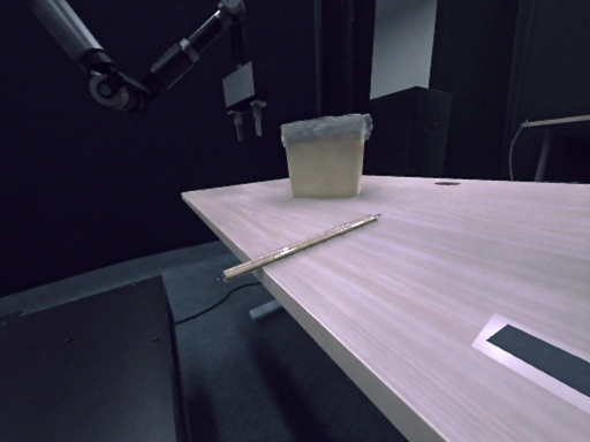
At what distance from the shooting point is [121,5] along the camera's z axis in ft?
3.182

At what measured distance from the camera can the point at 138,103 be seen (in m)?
0.523

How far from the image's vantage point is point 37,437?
233 mm

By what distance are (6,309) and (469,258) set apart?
1.940 metres

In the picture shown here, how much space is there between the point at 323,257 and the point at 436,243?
0.350 ft

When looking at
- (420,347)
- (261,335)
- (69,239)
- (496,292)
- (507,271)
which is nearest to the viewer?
(420,347)

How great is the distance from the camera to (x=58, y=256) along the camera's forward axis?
1.060 meters

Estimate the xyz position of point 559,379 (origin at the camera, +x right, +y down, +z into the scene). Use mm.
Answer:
(97, 58, 78)

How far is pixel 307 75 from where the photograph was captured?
1513 millimetres

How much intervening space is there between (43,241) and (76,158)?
1.395ft

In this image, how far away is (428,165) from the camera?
1.759 meters

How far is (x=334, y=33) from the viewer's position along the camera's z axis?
1.745 meters

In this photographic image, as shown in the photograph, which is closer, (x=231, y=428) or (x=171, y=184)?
(x=231, y=428)

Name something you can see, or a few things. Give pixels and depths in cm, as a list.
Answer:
- container (309,128): 38.5 cm
- cream coloured square bin (312,173): 42.3 cm

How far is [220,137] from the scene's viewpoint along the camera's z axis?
4.265ft

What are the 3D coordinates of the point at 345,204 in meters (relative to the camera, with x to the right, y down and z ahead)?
(0.087, -0.029, 0.371)

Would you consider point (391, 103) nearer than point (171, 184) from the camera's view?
No

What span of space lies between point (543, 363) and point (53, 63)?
5.218 feet
